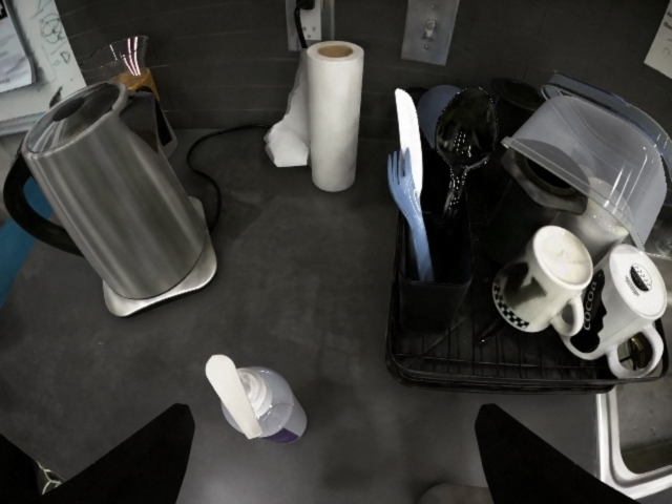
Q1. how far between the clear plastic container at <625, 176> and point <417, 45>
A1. Approx. 12.8 inches.

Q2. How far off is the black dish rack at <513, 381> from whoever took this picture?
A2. Approx. 8.8 inches.

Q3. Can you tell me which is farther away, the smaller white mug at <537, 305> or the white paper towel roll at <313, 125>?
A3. The white paper towel roll.

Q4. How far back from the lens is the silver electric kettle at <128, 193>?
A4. Approx. 10.7 inches.

